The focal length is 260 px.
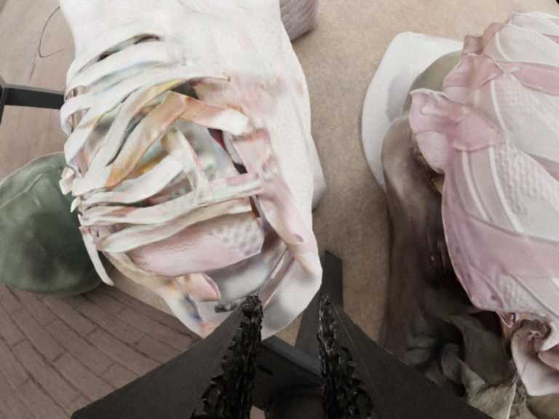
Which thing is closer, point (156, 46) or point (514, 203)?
point (156, 46)

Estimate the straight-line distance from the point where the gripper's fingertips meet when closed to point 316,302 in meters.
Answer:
0.249

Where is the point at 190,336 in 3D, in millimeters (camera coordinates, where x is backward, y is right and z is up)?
(-609, -242, -344)

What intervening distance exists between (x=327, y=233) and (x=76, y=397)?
660mm

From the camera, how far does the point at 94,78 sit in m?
0.061

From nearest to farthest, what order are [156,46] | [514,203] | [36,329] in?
[156,46] → [514,203] → [36,329]

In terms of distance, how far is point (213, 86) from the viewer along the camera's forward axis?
7.6cm

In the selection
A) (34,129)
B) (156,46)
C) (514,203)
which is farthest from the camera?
(34,129)

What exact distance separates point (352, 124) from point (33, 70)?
1484 mm

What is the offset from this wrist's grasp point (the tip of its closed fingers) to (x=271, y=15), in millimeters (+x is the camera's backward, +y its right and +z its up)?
(-7, -8, 135)

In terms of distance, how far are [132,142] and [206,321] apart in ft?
0.340

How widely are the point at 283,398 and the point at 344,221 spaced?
15.58 inches

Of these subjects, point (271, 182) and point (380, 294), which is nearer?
point (271, 182)

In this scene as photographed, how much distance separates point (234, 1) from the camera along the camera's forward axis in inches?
3.57

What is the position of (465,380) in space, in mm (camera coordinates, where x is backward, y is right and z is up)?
(-190, 211, -194)

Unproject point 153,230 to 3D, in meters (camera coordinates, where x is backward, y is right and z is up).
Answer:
(-0.077, -0.041, -0.007)

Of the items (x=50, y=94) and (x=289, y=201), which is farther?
(x=50, y=94)

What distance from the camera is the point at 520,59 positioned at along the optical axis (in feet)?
0.260

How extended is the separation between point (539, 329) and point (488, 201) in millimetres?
100

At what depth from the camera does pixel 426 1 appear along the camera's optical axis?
0.386 meters

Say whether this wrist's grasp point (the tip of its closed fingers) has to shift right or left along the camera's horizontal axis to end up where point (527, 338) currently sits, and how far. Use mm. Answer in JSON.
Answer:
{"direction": "right", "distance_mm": 210}

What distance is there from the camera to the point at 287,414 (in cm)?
14.7

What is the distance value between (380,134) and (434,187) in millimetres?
256

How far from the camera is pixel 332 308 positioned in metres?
0.079

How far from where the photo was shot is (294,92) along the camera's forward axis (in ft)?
0.483

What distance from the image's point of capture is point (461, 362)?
8.34 inches

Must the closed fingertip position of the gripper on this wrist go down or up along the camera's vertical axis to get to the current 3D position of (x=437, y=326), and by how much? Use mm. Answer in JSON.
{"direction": "down", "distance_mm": 115}
